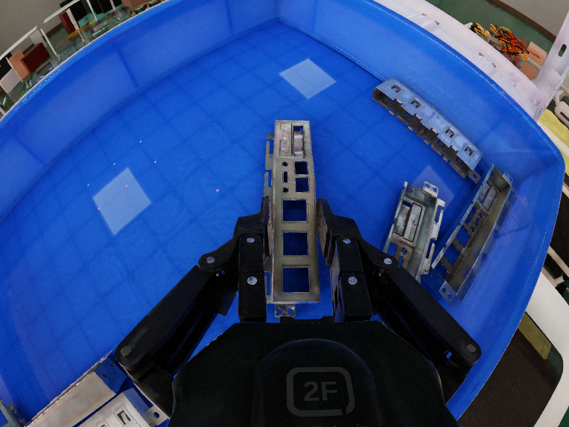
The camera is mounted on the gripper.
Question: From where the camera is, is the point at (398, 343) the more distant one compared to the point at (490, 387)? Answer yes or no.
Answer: No.

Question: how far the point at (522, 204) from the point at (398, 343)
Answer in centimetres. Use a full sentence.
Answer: A string stretched from the point at (522, 204) to the point at (398, 343) would measure 18.1 cm.

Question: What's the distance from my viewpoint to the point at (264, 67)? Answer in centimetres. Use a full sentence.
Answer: From the lens, the point at (264, 67) is about 24.2 cm away.

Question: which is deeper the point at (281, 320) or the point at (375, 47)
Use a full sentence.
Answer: Given the point at (281, 320) and the point at (375, 47), the farther one from the lens is the point at (375, 47).

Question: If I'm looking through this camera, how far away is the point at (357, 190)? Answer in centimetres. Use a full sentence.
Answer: Seen from the camera, the point at (357, 190) lies at a depth of 19.5 cm.

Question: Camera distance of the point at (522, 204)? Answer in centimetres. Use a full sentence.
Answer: The image puts the point at (522, 204) at a depth of 15.5 cm.

